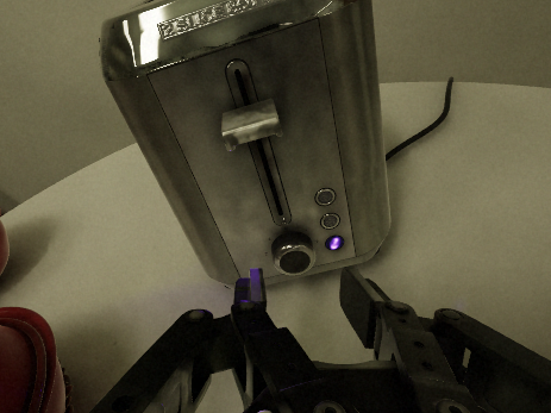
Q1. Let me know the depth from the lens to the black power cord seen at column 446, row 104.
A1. 34.8 cm

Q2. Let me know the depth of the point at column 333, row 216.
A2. 19.0 cm

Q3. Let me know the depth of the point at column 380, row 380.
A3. 8.5 cm

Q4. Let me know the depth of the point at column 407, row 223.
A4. 25.5 cm

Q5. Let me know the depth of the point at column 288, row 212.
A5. 18.5 cm

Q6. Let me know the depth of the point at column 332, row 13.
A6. 13.4 cm

